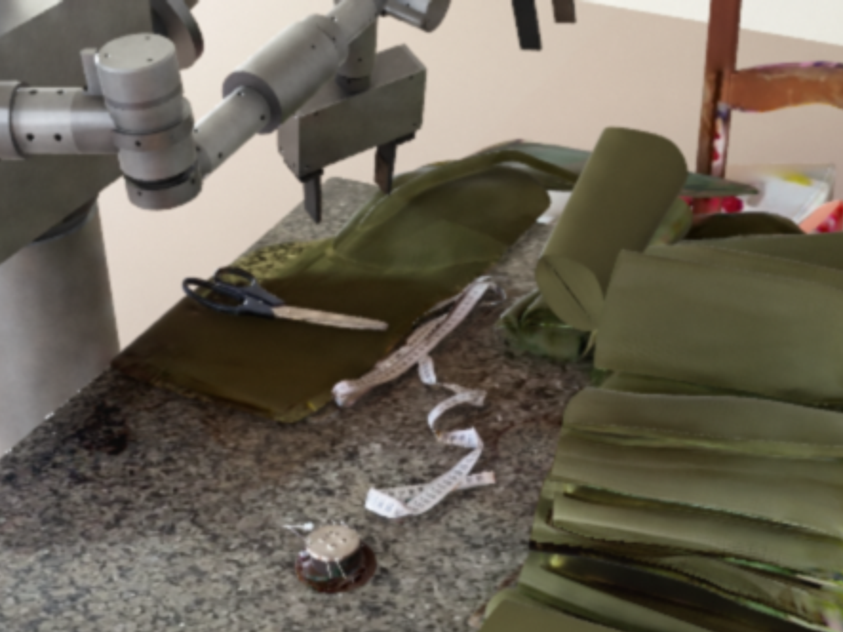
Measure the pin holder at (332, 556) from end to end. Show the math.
Physical size ≈ 6.4 cm
Endpoints: (315, 529), (349, 589)
Size in the image = √((349 - 315)² + (589 - 529)²) = 69 px
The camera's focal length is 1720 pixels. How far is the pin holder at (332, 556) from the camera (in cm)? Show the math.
Distance from the camera = focal length × physical size / size in the image = 1720 × 6.4 / 69 = 159.5 cm
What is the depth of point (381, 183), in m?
1.849
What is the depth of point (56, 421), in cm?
172.1
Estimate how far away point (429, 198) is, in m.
2.029
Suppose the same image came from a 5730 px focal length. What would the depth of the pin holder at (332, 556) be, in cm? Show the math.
Distance from the camera = focal length × physical size / size in the image = 5730 × 6.4 / 69 = 531.5 cm
